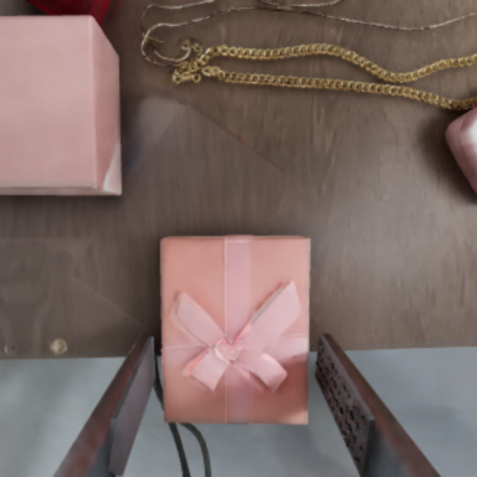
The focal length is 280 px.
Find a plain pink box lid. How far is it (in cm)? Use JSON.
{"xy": [27, 77], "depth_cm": 12.1}
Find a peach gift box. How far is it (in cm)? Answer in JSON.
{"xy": [209, 299], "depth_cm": 13.1}
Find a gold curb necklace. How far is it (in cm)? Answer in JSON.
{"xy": [454, 63], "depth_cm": 14.8}
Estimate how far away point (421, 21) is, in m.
0.15
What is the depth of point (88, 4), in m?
0.13
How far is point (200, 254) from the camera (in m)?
0.13
